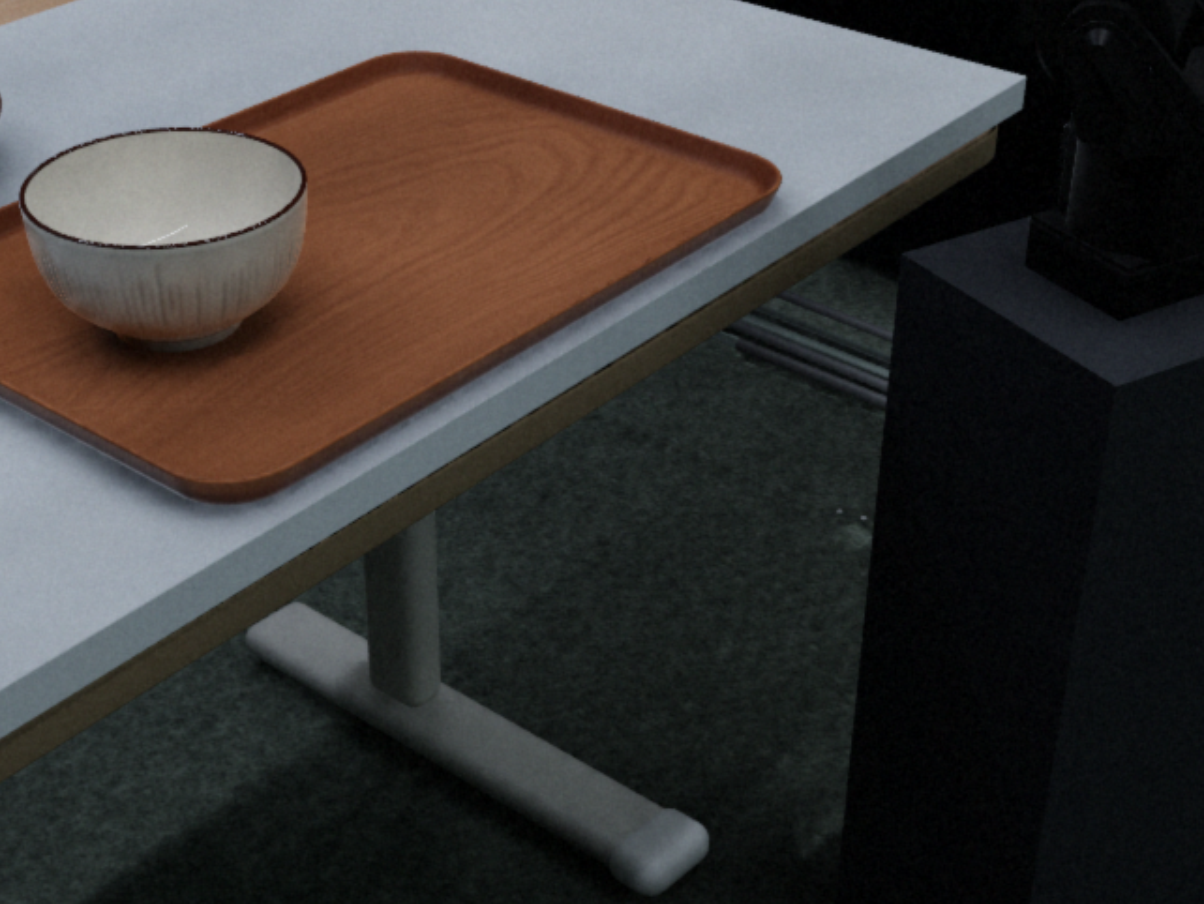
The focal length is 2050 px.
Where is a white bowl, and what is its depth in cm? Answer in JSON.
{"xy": [154, 242], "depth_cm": 90.1}
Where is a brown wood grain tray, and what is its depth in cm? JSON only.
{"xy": [544, 195], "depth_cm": 98.6}
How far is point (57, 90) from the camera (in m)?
1.109
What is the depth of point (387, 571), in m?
1.551
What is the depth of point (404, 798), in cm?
157.6
